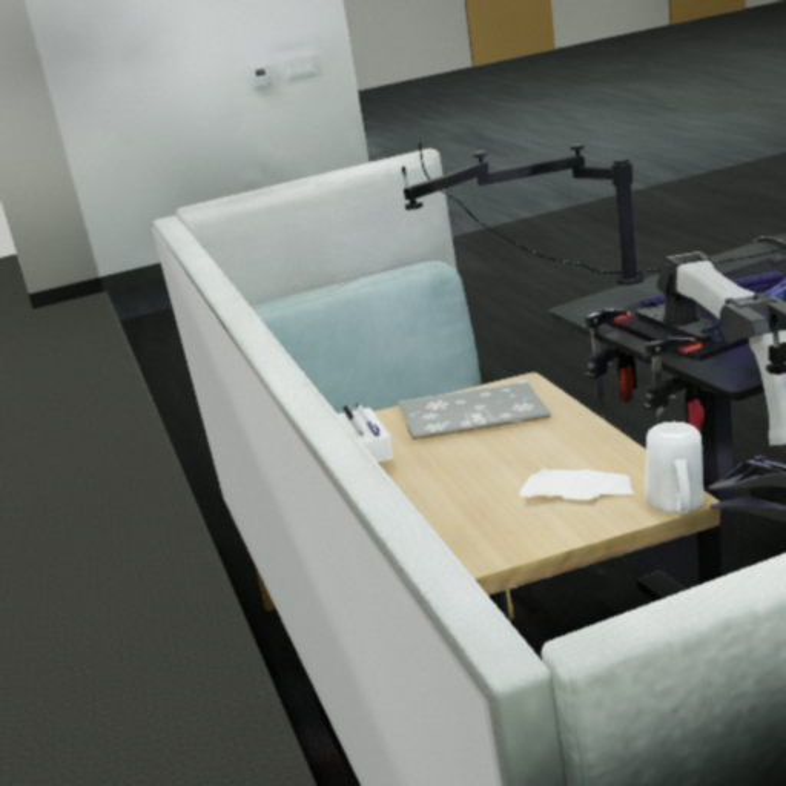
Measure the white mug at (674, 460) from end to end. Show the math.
Real span ≈ 14.2 cm
Endpoints: (674, 422), (674, 514)
Apparent span = 514 - 422 = 92 px
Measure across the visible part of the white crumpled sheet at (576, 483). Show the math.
Real span ≈ 17.2 cm
Endpoints: (525, 482), (630, 486)
Apparent span = √((630 - 525)² + (486 - 482)²) = 105 px
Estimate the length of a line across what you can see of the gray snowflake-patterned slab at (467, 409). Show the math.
Real span ≈ 26.4 cm
Endpoints: (405, 420), (540, 398)
Apparent span = √((540 - 405)² + (420 - 398)²) = 137 px
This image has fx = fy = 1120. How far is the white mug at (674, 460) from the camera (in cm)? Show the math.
Distance = focal length · real span / apparent span = 1120 · 14.2 / 92 = 172.9 cm
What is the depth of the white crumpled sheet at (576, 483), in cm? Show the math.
Distance = focal length · real span / apparent span = 1120 · 17.2 / 105 = 183.5 cm
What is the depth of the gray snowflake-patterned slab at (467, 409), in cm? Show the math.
Distance = focal length · real span / apparent span = 1120 · 26.4 / 137 = 215.8 cm
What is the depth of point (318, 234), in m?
2.67
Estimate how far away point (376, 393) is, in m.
2.72
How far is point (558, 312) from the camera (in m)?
2.38
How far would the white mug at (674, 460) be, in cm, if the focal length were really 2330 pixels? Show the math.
Distance = focal length · real span / apparent span = 2330 · 14.2 / 92 = 359.6 cm
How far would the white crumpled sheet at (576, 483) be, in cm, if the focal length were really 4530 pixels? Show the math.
Distance = focal length · real span / apparent span = 4530 · 17.2 / 105 = 742.1 cm
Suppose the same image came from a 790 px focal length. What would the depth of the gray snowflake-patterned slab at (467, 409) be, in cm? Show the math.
Distance = focal length · real span / apparent span = 790 · 26.4 / 137 = 152.2 cm
